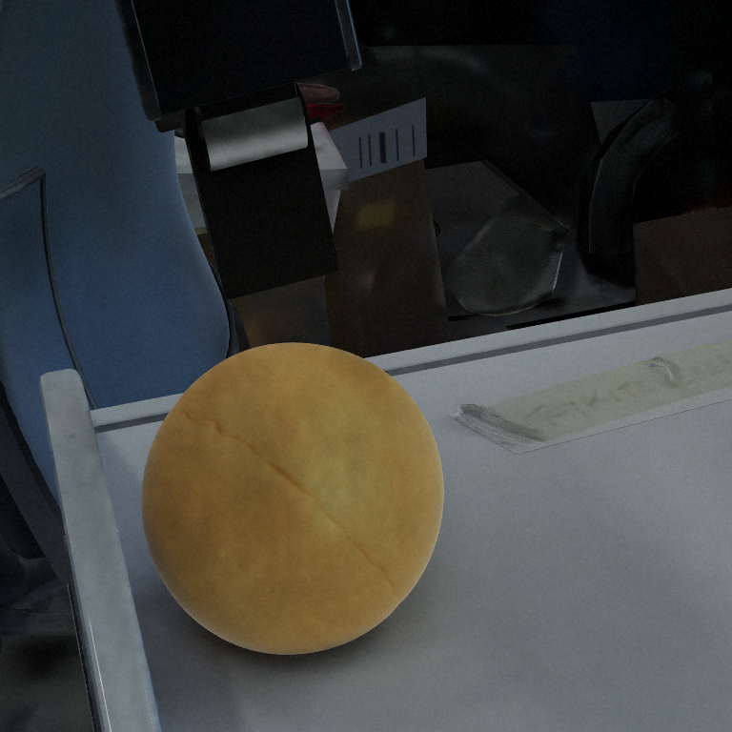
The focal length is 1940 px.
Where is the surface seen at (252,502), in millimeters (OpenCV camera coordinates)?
(-23, 27, 389)

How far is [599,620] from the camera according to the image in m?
0.419

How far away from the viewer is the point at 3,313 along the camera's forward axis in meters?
1.026

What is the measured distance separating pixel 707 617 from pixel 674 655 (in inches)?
0.61

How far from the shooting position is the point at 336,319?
7.000 ft

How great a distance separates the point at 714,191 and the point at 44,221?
1.265m

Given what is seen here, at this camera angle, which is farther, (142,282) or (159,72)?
(142,282)

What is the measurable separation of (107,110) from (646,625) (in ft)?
2.374

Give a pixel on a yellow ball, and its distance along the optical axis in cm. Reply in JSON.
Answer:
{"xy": [265, 526], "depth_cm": 38.9}

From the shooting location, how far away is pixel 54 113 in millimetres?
1028

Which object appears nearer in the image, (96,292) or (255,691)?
(255,691)

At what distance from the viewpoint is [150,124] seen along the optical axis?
1.149 m

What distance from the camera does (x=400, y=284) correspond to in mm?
2149

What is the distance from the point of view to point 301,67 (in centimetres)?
30.2

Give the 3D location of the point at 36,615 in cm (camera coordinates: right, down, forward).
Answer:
(-19.5, 14.8, 115.0)

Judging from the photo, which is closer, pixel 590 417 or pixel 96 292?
pixel 590 417

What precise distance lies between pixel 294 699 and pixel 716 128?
78.38 inches

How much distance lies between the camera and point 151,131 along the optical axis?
1153 millimetres
